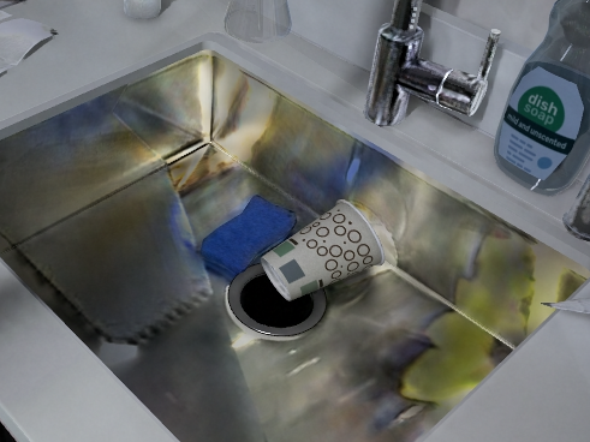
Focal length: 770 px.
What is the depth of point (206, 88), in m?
1.082
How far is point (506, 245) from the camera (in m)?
0.817
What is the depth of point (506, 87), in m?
0.807
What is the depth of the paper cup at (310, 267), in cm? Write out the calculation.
True span ≈ 13.7 cm
Edges: (278, 292), (370, 224)
Apparent span = sqrt((370 - 278)^2 + (292 - 224)^2) = 114 px
Distance from the camera = focal length * true span / apparent span = 770 * 13.7 / 114 = 92.5 cm
